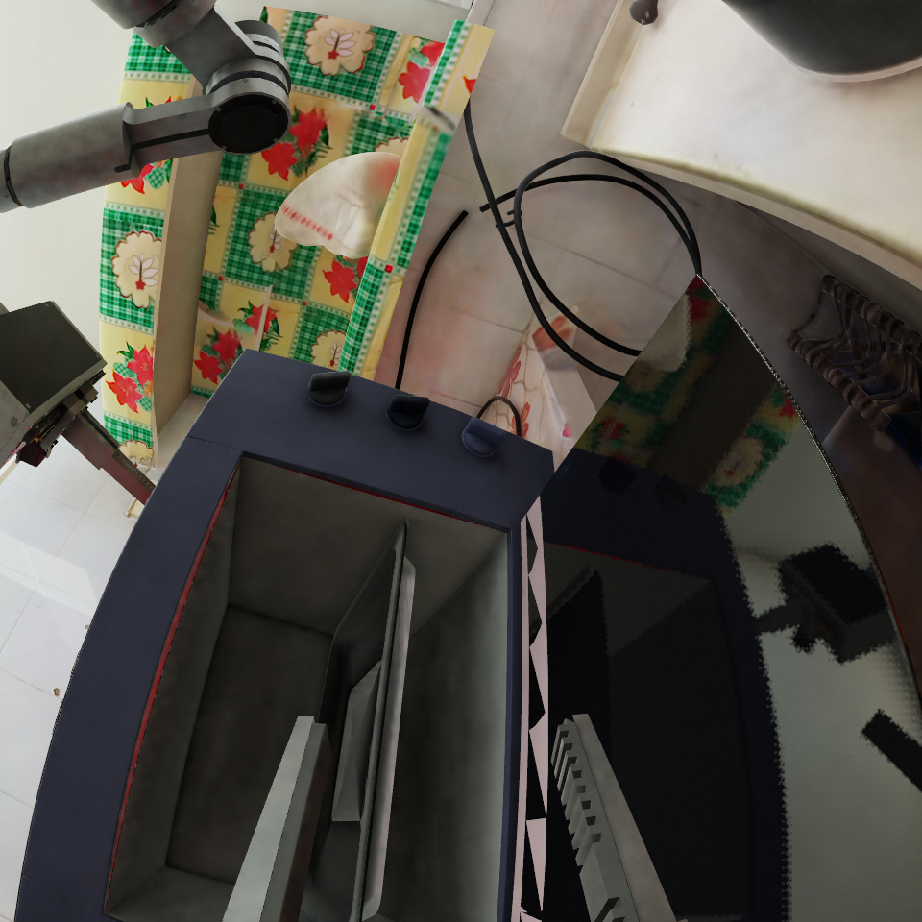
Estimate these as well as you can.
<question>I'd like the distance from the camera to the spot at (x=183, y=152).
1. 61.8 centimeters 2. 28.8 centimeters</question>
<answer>2</answer>
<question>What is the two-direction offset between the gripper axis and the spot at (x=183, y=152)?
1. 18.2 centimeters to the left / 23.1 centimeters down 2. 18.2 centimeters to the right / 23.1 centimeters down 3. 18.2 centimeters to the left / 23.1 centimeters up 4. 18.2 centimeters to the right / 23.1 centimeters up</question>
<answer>3</answer>
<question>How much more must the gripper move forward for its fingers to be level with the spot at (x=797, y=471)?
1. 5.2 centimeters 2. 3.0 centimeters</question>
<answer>1</answer>
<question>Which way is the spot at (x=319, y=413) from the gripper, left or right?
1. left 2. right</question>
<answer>1</answer>
